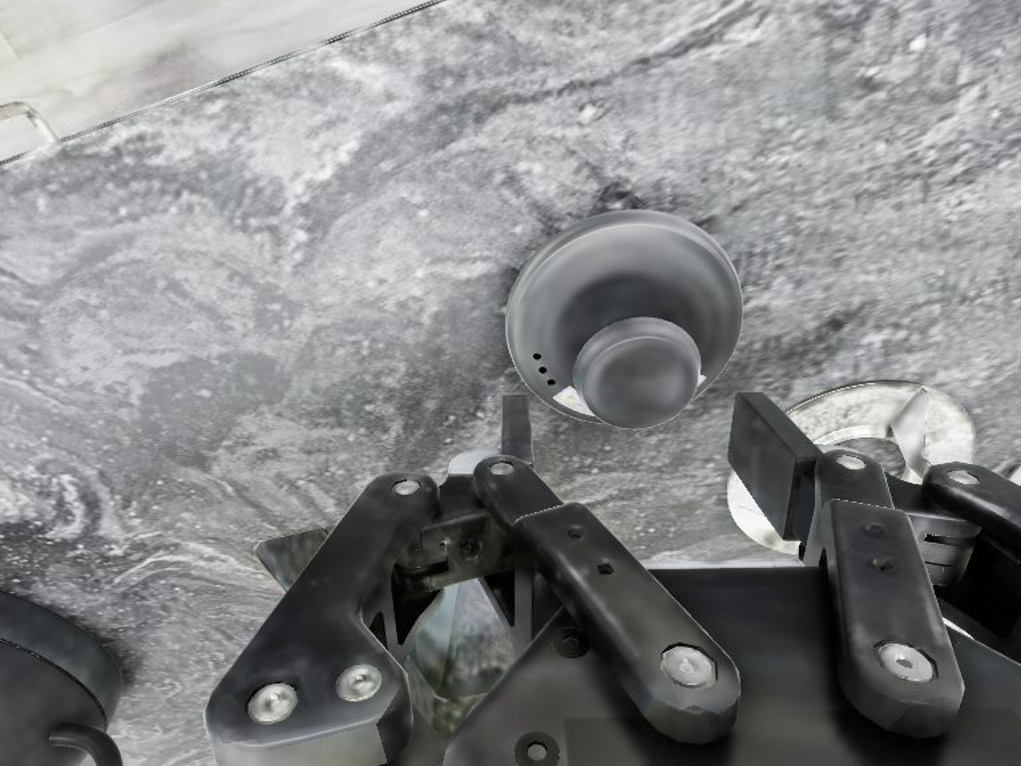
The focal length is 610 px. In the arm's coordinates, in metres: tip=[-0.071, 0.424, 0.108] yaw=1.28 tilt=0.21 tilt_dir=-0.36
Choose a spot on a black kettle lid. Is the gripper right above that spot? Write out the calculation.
Black kettle lid: at (610, 301)
Where the gripper would land: (619, 392)
Error right in the picture ≈ 0.000 m
Error up in the picture ≈ 0.017 m
Picture right, in the arm's axes = (cos(yaw), sin(yaw)) = (cos(1.28), sin(1.28)) = (0.287, 0.958)
Picture up, in the arm's axes = (-sin(yaw), cos(yaw)) = (-0.958, 0.287)
Move = error right * picture right + error up * picture up = 0.000 * (0.287, 0.958) + 0.017 * (-0.958, 0.287) = (-0.016, 0.005) m
Target = tip + move = (-0.071, 0.424) + (-0.016, 0.005) = (-0.087, 0.429) m
Length of the move = sqrt((-0.016)^2 + 0.005^2) = 0.017 m
Lined up (within 0.02 m)? 0.017 < 0.02, so yes
